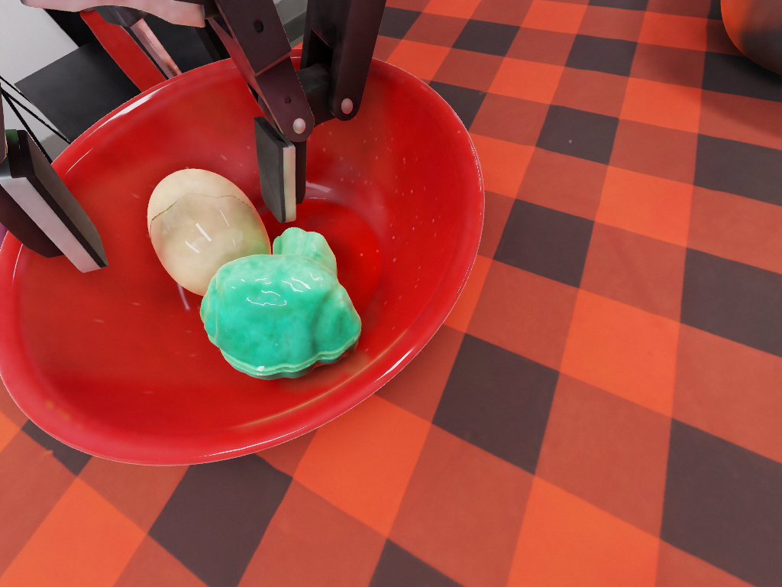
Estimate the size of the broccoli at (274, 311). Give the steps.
Actual size ≈ 4.5 cm
Endpoints: (216, 344), (336, 277)
Apparent size = √((336 - 216)² + (344 - 277)²) = 137 px
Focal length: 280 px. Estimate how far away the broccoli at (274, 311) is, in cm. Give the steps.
Depth = focal length × actual size / apparent size = 280 × 4.5 / 137 = 9.2 cm
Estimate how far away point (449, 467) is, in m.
0.107
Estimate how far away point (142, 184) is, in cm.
13.2
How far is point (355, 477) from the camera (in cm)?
10.9
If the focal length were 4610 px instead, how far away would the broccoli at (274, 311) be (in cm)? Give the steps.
Depth = focal length × actual size / apparent size = 4610 × 4.5 / 137 = 151.4 cm
